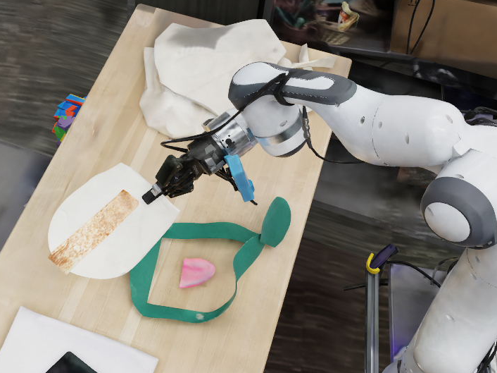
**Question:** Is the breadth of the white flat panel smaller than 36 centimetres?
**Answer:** Yep

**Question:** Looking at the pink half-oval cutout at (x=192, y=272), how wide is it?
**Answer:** 7 centimetres

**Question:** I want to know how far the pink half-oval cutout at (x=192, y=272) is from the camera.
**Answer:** 166 centimetres

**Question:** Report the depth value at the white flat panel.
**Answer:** 150 centimetres

